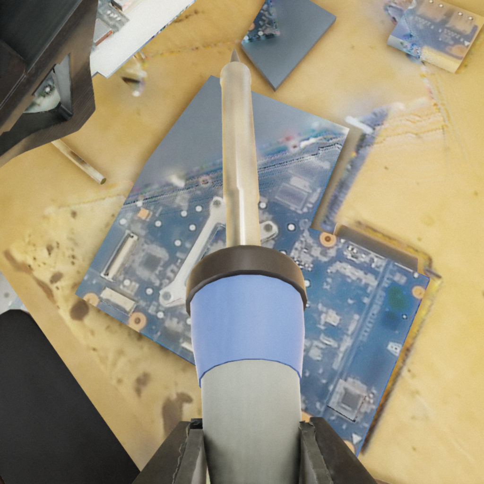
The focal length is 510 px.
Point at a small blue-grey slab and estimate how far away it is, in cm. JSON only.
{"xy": [283, 25], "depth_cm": 28.8}
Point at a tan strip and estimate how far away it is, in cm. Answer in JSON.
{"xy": [84, 167], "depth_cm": 26.4}
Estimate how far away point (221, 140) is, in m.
0.262
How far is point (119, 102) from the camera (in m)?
0.279
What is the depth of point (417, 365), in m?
0.238
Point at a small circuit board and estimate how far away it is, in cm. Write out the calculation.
Location: (434, 34)
Edges: (402, 16), (470, 46)
Size in pixels = √((470 − 402)² + (46 − 16)²) = 74 px
Actual size ≈ 4.1 cm
Distance = focal length × actual size / size in pixels = 510 × 4.1 / 74 = 28.3 cm
